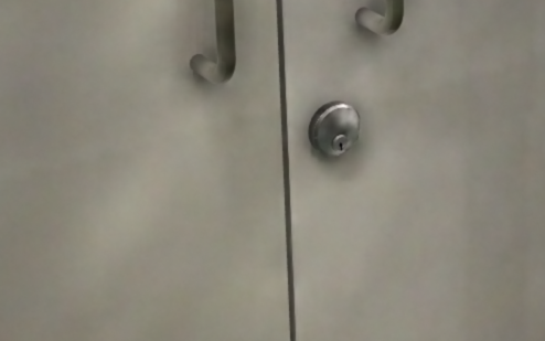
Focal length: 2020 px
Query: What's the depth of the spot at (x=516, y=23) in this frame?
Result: I'd say 93.4cm.
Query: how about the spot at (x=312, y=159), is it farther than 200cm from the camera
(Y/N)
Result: N
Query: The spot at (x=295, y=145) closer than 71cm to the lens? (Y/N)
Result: N
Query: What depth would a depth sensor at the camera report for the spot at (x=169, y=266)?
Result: The camera is 88.3cm from the spot at (x=169, y=266).
